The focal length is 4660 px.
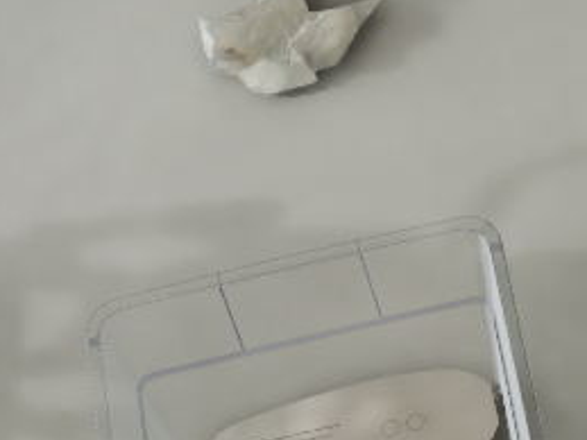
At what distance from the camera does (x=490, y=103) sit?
2.32m

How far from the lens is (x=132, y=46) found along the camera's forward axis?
238.8cm

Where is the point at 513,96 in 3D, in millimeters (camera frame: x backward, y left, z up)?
(-2323, -109, 61)

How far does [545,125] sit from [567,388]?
0.15m

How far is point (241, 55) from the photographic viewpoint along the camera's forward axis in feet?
7.69

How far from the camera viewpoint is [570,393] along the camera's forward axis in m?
2.22

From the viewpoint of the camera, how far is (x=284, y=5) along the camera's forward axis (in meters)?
2.35

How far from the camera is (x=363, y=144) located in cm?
232.6

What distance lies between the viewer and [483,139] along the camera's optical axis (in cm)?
231.3

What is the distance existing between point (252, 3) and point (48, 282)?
174 millimetres

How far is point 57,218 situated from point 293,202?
0.397 ft

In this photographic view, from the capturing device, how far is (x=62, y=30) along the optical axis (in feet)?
7.88

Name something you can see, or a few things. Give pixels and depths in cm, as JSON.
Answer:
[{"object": "crumpled white paper", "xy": [266, 30], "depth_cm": 234.2}]

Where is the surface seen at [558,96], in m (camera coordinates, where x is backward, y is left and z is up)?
(-2.317, -0.131, 0.061)
